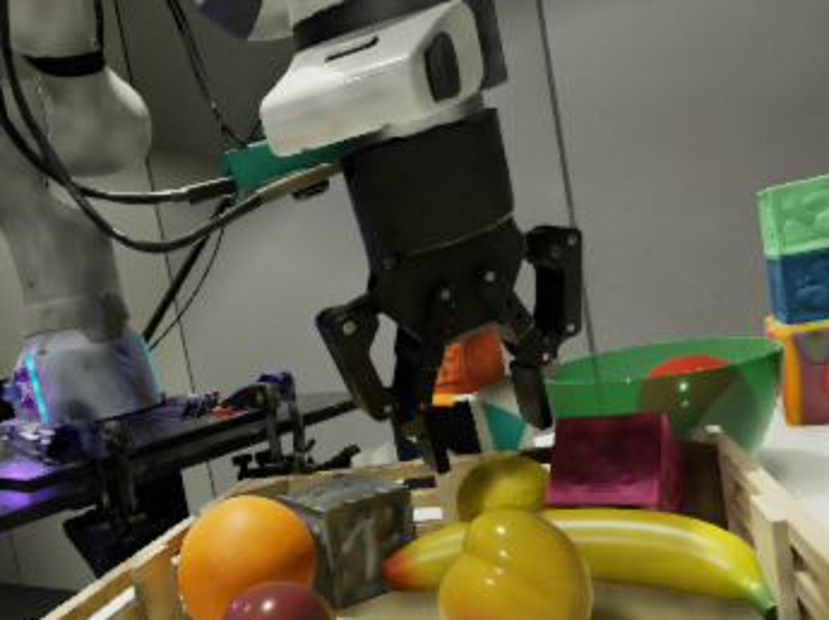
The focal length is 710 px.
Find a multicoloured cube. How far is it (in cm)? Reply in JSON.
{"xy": [815, 373], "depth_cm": 53.9}
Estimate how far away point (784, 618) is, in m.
0.26
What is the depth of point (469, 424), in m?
0.50
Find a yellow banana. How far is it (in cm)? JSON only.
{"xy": [616, 553], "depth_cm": 32.2}
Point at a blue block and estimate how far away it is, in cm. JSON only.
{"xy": [820, 282], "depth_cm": 54.0}
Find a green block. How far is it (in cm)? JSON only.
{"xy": [808, 229], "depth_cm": 53.9}
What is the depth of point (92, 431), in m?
0.60
